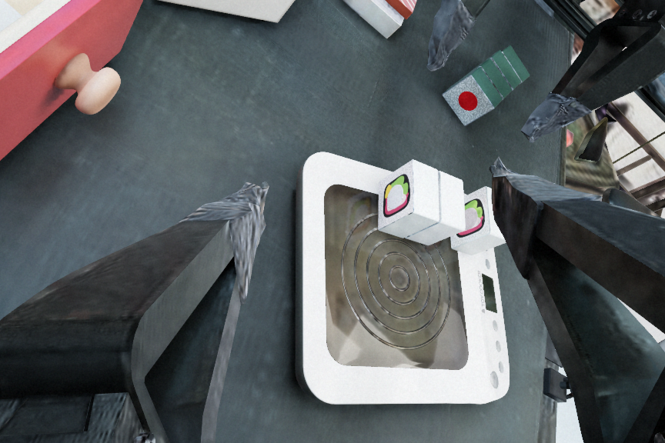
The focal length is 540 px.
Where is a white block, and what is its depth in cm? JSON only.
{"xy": [386, 20], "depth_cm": 45.7}
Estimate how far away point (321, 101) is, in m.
0.40
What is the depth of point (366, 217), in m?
0.35
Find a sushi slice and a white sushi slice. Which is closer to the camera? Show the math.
Sushi slice: at (502, 89), depth ≈ 49.0 cm
White sushi slice: at (456, 222), depth ≈ 34.1 cm
Comparison: 34.1 < 49.0
Closer: white sushi slice
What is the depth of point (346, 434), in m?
0.33
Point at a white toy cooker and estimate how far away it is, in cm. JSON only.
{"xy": [413, 304], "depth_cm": 34.8}
